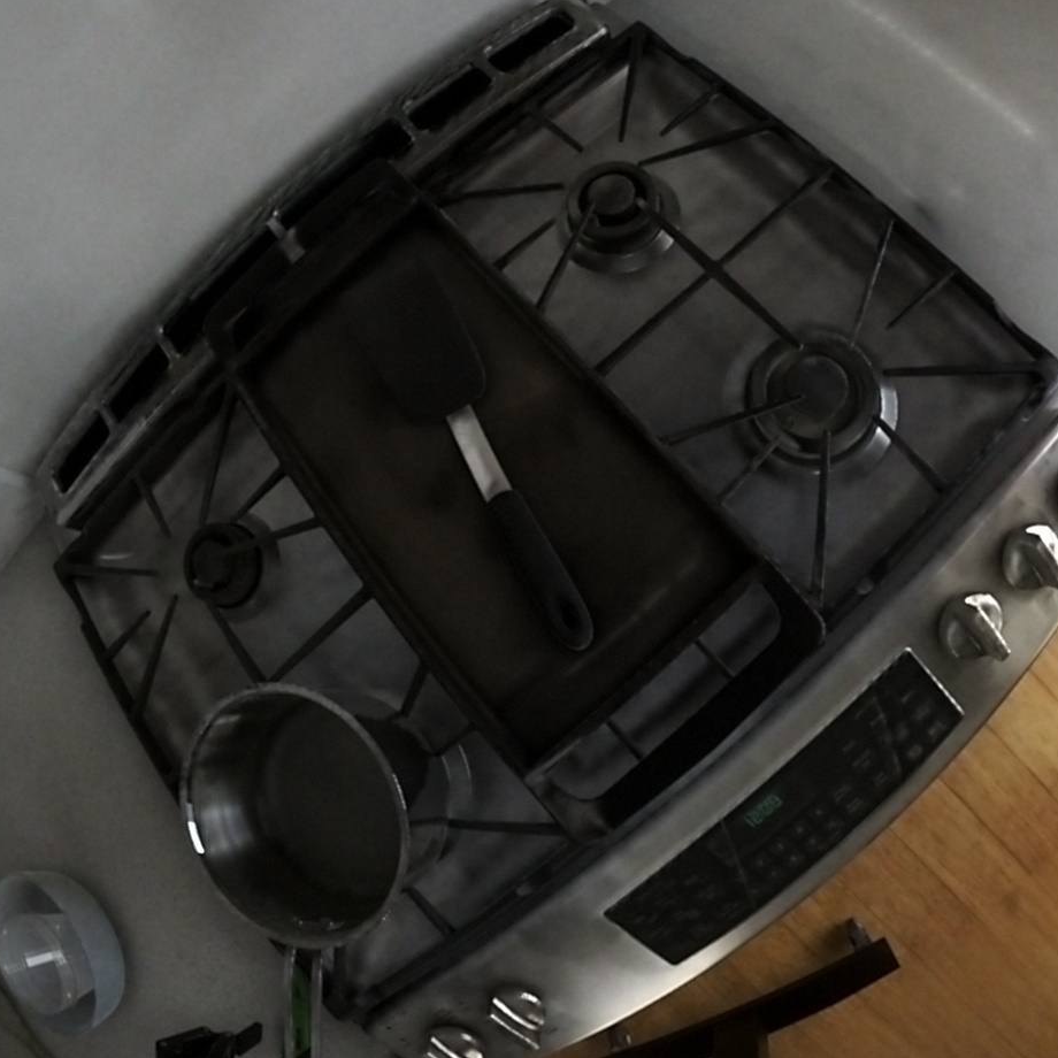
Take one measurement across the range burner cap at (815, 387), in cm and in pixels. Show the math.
Real span ~ 5.0 cm
Endpoints: (792, 364), (838, 410)
Apparent span = sqrt((838 - 792)**2 + (410 - 364)**2) = 65 px
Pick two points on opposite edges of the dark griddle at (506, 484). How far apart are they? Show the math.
Real span ~ 21.9 cm
Endpoints: (378, 598), (612, 391)
Apparent span = sqrt((612 - 378)**2 + (598 - 391)**2) = 312 px
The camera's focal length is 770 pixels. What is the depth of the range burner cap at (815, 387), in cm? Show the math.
Depth = focal length * real span / apparent span = 770 * 5.0 / 65 = 59.2 cm
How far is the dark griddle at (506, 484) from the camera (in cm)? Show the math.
Depth = focal length * real span / apparent span = 770 * 21.9 / 312 = 54.0 cm
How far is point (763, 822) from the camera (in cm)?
49.7
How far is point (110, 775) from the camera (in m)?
0.57
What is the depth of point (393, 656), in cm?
59.8
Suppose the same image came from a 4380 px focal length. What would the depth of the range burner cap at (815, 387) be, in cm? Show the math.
Depth = focal length * real span / apparent span = 4380 * 5.0 / 65 = 336.9 cm
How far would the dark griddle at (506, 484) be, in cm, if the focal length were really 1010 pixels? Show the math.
Depth = focal length * real span / apparent span = 1010 * 21.9 / 312 = 70.9 cm
